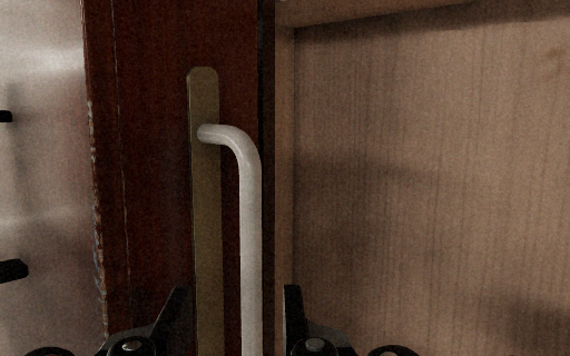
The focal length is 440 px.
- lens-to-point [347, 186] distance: 32.0 cm.
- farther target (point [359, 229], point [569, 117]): Point [359, 229].
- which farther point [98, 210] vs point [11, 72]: Point [11, 72].
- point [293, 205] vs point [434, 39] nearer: Point [434, 39].
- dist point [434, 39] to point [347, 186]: 11.4 cm.
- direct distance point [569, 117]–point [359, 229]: 14.9 cm.
